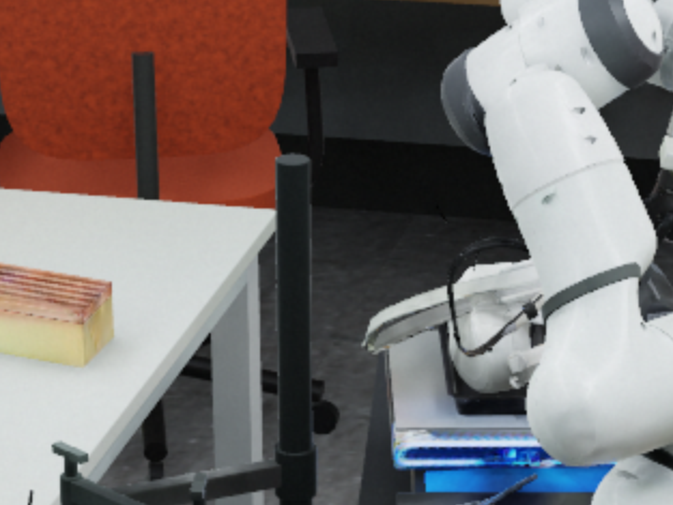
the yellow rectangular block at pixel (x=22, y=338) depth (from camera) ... 3.9m.
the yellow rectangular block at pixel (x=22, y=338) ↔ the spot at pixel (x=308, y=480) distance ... 0.8m.
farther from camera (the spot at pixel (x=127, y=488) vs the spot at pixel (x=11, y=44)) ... The spot at pixel (x=11, y=44).
